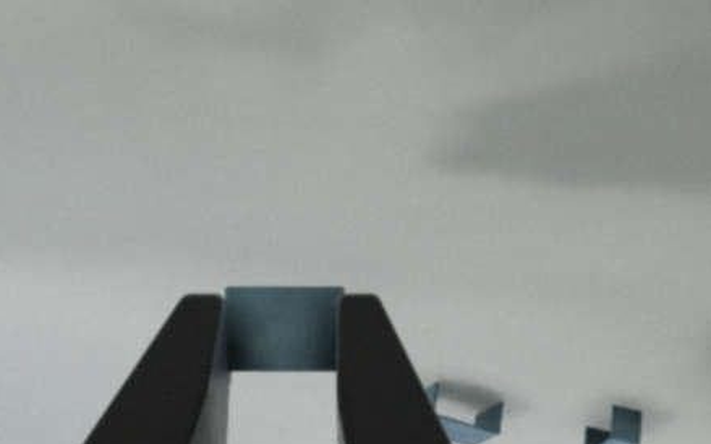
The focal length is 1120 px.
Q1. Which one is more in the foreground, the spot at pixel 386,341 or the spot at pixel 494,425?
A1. The spot at pixel 386,341.

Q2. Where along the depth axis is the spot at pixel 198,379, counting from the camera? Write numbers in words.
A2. Four inches.

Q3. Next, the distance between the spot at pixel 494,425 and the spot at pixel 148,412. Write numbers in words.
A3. Four inches.

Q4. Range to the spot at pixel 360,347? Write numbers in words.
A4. Four inches.

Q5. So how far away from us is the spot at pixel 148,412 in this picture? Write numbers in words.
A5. Four inches.

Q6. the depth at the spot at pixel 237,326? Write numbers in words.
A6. Five inches.

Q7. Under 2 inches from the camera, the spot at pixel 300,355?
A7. No.

